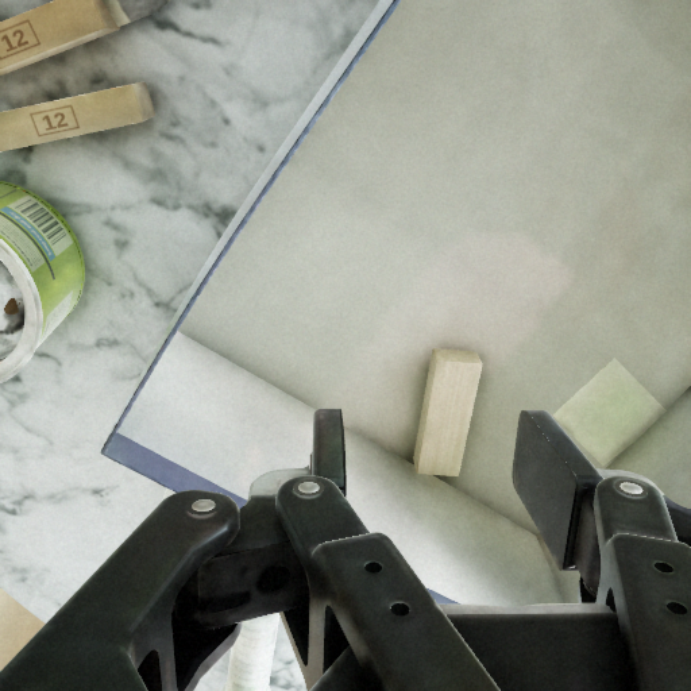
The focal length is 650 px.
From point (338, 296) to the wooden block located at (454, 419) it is 3.7 inches.
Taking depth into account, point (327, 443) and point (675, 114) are 10.5 inches apart.
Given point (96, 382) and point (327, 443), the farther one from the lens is point (96, 382).
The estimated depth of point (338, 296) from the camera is 13.5 inches.
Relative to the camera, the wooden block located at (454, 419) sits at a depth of 14.2 inches.
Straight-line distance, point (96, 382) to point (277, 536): 11.0 inches.
